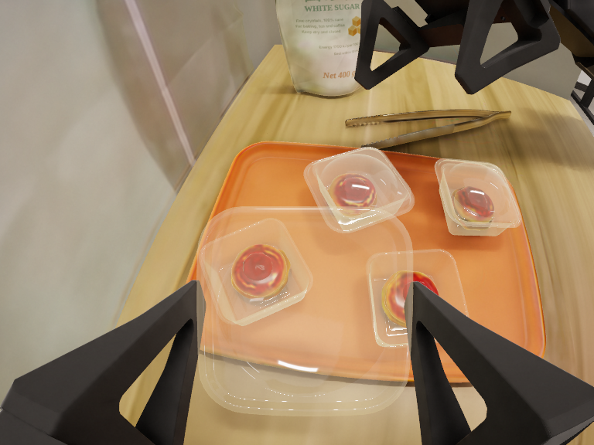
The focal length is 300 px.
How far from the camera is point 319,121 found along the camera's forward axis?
1.141 ft

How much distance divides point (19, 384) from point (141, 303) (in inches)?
8.22

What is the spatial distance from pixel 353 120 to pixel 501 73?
8.85 inches

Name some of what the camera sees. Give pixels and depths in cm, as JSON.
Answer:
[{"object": "clear container lid", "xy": [276, 347], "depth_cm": 11.4}]

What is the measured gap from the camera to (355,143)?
12.69 inches

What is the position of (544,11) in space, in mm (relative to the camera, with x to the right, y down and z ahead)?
(129, -110, 93)

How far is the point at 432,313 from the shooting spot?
0.274ft

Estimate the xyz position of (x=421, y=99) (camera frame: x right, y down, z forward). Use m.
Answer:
(0.172, -0.170, 0.372)

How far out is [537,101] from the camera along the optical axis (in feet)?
1.25

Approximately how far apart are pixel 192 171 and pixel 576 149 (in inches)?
21.30

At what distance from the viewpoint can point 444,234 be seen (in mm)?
248

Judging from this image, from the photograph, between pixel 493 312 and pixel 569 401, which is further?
pixel 493 312

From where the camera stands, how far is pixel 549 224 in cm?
24.7

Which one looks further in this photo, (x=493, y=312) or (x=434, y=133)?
(x=434, y=133)

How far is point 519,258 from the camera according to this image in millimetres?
224

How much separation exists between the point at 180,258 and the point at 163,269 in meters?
0.02

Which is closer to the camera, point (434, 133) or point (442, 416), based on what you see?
point (442, 416)

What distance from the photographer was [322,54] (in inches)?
13.09
